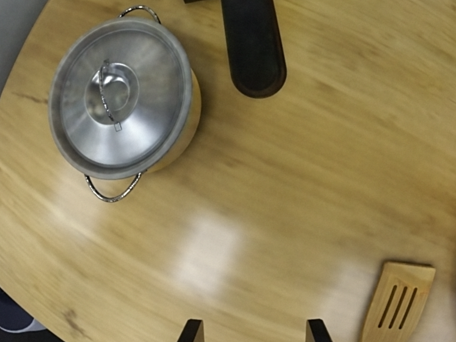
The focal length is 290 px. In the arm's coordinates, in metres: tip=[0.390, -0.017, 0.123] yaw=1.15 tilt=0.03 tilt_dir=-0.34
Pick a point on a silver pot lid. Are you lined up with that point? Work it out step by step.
Silver pot lid: at (131, 120)
Spot straight below the gripper: (256, 254)
Error right in the picture ≈ -0.086 m
Error up in the picture ≈ 0.103 m
Picture right, in the arm's axes = (cos(yaw), sin(yaw)) = (cos(1.15), sin(1.15)) = (0.408, 0.913)
Picture up, in the arm's axes = (-sin(yaw), cos(yaw)) = (-0.913, 0.408)
Move = error right × picture right + error up × picture up = -0.086 × (0.408, 0.913) + 0.103 × (-0.913, 0.408) = (-0.129, -0.036) m
Target = tip + move = (0.390, -0.017) + (-0.129, -0.036) = (0.261, -0.053) m
Distance to move = √((-0.129)² + (-0.036)²) = 0.134 m
Lined up (within 0.02 m)? 0.134 ≥ 0.02, so no
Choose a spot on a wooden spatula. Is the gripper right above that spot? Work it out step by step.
Wooden spatula: at (404, 313)
Spot straight below the gripper: (256, 254)
Error right in the picture ≈ 0.137 m
Error up in the picture ≈ -0.069 m
Picture right, in the arm's axes = (cos(yaw), sin(yaw)) = (cos(1.15), sin(1.15)) = (0.408, 0.913)
Picture up, in the arm's axes = (-sin(yaw), cos(yaw)) = (-0.913, 0.408)
Move = error right × picture right + error up × picture up = 0.137 × (0.408, 0.913) + (-0.069) × (-0.913, 0.408) = (0.119, 0.097) m
Target = tip + move = (0.390, -0.017) + (0.119, 0.097) = (0.509, 0.080) m
Distance to move = √(0.119² + 0.097²) = 0.154 m
Lined up (within 0.02 m)? 0.154 ≥ 0.02, so no
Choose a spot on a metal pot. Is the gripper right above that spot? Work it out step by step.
Metal pot: at (176, 150)
Spot straight below the gripper: (256, 254)
Error right in the picture ≈ -0.060 m
Error up in the picture ≈ 0.085 m
Picture right, in the arm's axes = (cos(yaw), sin(yaw)) = (cos(1.15), sin(1.15)) = (0.408, 0.913)
Picture up, in the arm's axes = (-sin(yaw), cos(yaw)) = (-0.913, 0.408)
Move = error right × picture right + error up × picture up = -0.060 × (0.408, 0.913) + 0.085 × (-0.913, 0.408) = (-0.102, -0.020) m
Target = tip + move = (0.390, -0.017) + (-0.102, -0.020) = (0.288, -0.037) m
Distance to move = √((-0.102)² + (-0.020)²) = 0.104 m
Lined up (within 0.02 m)? 0.104 ≥ 0.02, so no
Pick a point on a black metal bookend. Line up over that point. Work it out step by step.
Black metal bookend: at (245, 7)
Spot straight below the gripper: (256, 254)
Error right in the picture ≈ -0.012 m
Error up in the picture ≈ 0.217 m
Picture right, in the arm's axes = (cos(yaw), sin(yaw)) = (cos(1.15), sin(1.15)) = (0.408, 0.913)
Picture up, in the arm's axes = (-sin(yaw), cos(yaw)) = (-0.913, 0.408)
Move = error right × picture right + error up × picture up = -0.012 × (0.408, 0.913) + 0.217 × (-0.913, 0.408) = (-0.203, 0.078) m
Target = tip + move = (0.390, -0.017) + (-0.203, 0.078) = (0.187, 0.061) m
Distance to move = √((-0.203)² + 0.078²) = 0.217 m
Lined up before moving (within 0.02 m)? 0.217 ≥ 0.02, so no
